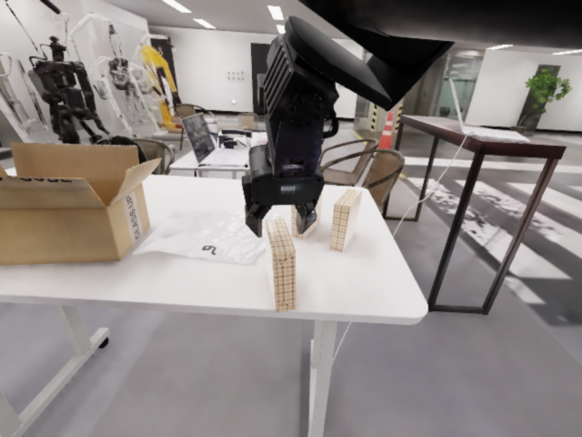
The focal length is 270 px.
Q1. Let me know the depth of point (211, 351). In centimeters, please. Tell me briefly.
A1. 123.2 centimeters, roughly.

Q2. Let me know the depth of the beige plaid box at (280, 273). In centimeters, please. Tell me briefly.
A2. 35.9 centimeters, roughly.

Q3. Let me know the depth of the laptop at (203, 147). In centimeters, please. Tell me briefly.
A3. 157.9 centimeters, roughly.

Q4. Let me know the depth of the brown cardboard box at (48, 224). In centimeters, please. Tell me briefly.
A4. 46.0 centimeters, roughly.

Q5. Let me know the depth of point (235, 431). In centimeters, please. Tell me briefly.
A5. 95.0 centimeters, roughly.

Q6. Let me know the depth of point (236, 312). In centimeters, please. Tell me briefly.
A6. 40.5 centimeters, roughly.

